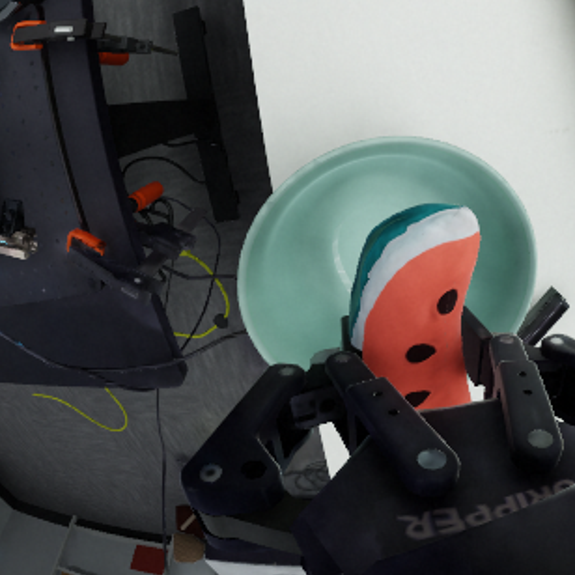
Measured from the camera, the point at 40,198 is 30.7 centimetres away.
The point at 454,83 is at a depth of 20.3 centimetres.
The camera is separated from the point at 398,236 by 11.2 centimetres.
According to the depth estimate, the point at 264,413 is 9.5 centimetres from the camera.
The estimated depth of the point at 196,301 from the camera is 122.6 centimetres.
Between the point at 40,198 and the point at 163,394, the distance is 131.3 centimetres.
